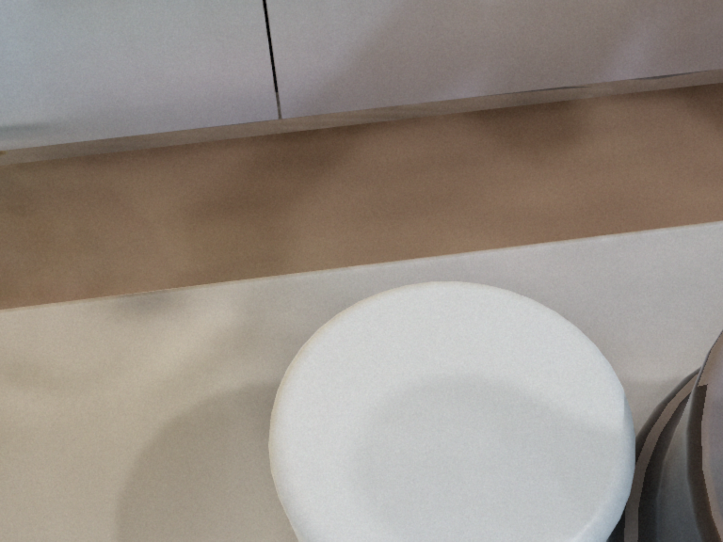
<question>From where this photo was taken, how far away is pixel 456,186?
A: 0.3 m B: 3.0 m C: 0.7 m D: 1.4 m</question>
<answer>D</answer>
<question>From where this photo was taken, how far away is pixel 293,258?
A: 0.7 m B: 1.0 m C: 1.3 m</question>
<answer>C</answer>
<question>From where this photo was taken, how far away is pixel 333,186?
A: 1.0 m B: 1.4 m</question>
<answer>B</answer>
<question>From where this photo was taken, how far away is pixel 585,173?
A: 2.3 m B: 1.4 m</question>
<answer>B</answer>
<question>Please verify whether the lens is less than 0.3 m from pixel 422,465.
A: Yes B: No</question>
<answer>A</answer>
